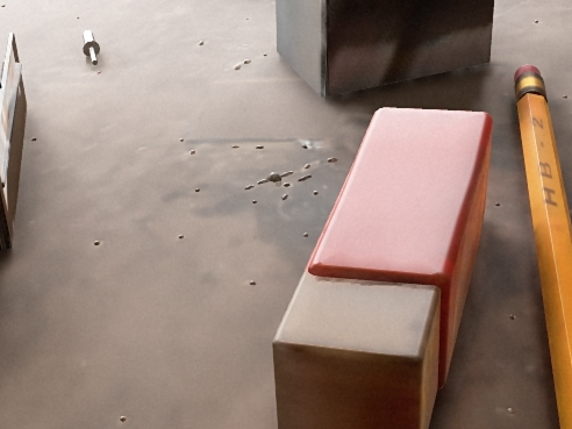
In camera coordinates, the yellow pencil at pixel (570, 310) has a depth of 8 in.
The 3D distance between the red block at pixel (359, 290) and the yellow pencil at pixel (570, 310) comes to 2 in.
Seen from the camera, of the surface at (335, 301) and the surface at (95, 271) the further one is the surface at (95, 271).
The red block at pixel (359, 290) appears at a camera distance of 7 in.
